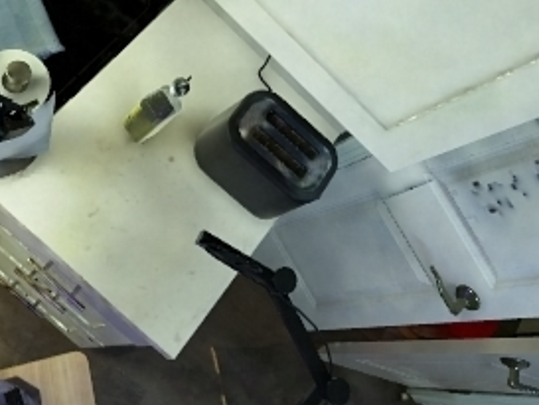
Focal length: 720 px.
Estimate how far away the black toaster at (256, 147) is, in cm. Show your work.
Actual span ≈ 25.5 cm
Opposite edges: (219, 114), (315, 199)
Span in the image = sqrt((315 - 219)^2 + (199 - 114)^2) = 128 px
Distance = focal length * actual span / span in the image = 720 * 25.5 / 128 = 143.4 cm
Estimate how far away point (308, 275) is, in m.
2.197
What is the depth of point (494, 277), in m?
1.570
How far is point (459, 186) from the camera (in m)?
1.523
